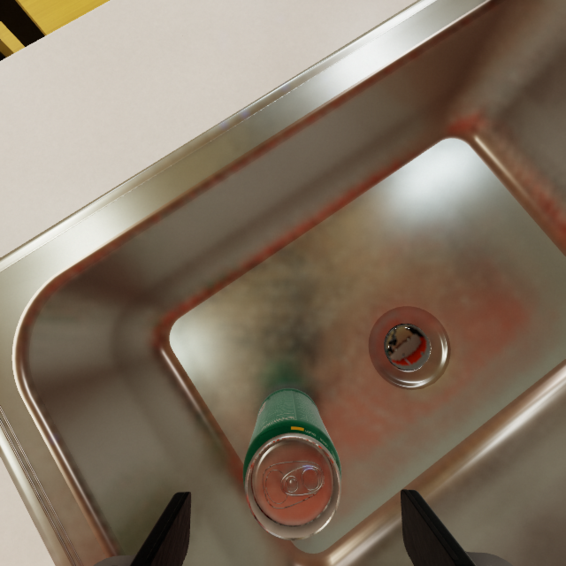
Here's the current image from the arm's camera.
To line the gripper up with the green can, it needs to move 0.001 meters to the left.
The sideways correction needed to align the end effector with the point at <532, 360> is 0.225 meters to the right.
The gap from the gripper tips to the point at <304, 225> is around 0.210 meters.
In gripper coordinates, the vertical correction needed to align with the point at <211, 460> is 0.038 meters down.
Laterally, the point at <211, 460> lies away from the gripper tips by 0.065 meters to the left.
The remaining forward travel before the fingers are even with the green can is 0.022 meters.
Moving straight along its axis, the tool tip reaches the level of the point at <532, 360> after 0.122 meters.
